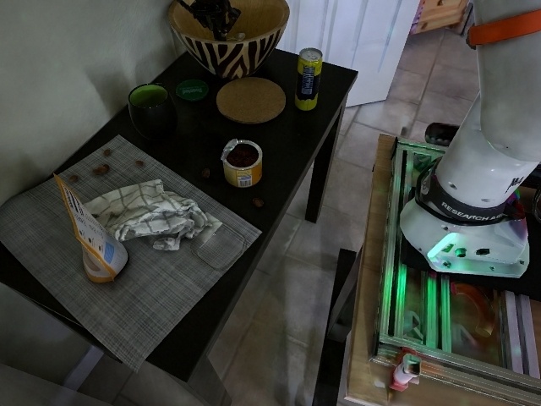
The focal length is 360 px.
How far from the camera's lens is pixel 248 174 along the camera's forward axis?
0.751 metres

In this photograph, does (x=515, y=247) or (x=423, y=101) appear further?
(x=423, y=101)

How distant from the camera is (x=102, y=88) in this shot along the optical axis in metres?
0.851

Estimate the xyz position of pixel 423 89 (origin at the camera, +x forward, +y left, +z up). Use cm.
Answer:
(218.7, -93.0, 68.9)

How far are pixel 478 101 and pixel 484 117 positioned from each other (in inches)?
5.73

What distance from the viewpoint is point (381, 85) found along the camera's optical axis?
2.009 meters

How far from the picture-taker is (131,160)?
0.825 m

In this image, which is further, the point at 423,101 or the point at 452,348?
the point at 423,101

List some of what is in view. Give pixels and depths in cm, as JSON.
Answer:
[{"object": "green lid", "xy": [188, 93], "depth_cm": 96.3}, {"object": "round cork board", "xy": [244, 93], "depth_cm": 96.0}, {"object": "orange food pouch", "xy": [102, 265], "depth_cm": 57.8}, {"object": "food tub", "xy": [247, 176], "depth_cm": 75.5}, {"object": "checked white cloth", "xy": [145, 209], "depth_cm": 66.9}]

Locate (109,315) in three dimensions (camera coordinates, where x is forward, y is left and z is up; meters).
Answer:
(0.618, 0.276, -0.192)

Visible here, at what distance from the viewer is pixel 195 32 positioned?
3.341 ft

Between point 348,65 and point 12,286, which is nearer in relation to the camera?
point 12,286

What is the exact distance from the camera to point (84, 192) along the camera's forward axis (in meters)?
0.770

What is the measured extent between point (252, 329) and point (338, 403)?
37.9cm

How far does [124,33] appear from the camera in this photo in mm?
850

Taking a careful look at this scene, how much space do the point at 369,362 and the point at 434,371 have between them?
9.8 centimetres

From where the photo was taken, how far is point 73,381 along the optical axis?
117.2 centimetres

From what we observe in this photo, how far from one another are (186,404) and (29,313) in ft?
1.920
